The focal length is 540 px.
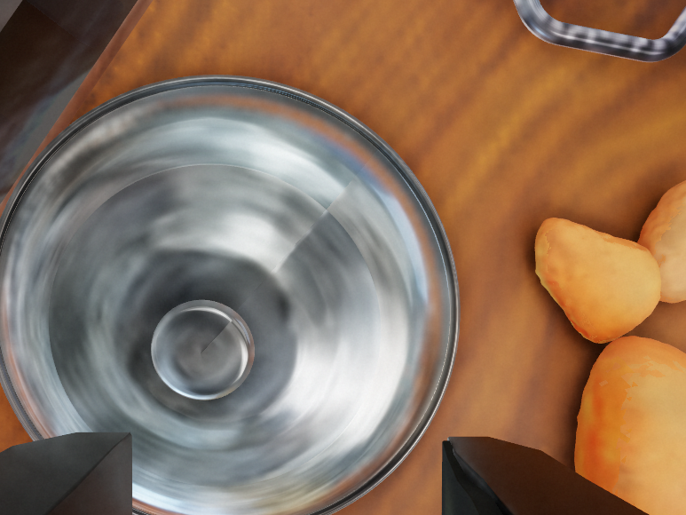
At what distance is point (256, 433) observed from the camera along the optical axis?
0.101m

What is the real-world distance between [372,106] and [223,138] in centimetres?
3.1

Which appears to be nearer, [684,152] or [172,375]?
[172,375]

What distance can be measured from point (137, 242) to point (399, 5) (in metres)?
0.067

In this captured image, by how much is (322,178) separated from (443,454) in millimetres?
51

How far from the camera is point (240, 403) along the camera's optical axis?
9.9 cm

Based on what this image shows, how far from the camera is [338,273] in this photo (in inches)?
3.87

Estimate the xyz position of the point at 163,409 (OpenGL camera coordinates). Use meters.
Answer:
(-0.033, -0.028, -0.099)

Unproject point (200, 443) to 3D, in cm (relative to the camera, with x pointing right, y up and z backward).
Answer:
(-2.7, -3.5, -10.1)

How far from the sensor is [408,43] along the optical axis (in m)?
0.105

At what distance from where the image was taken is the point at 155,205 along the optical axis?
95 mm

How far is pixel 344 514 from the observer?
120 mm

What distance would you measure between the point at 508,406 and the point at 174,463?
2.75 inches

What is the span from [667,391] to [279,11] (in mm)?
99

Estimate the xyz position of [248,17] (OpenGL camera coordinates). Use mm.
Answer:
(-18, 46, -104)

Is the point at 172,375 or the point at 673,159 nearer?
the point at 172,375

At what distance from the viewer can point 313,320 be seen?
0.098 meters

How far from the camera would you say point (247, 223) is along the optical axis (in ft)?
0.313

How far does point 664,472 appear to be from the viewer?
0.317ft
